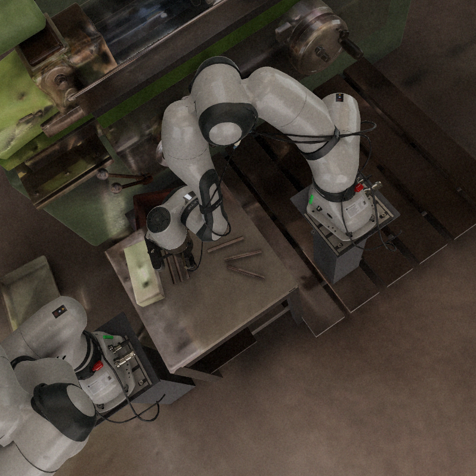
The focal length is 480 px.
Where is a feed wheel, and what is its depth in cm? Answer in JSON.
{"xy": [314, 48], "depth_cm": 169.4}
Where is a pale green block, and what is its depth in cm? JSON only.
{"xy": [138, 255], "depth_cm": 156.6}
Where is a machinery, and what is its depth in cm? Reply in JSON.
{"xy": [161, 34], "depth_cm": 165.2}
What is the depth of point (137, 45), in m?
1.63
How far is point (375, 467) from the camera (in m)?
1.86
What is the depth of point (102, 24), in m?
1.69
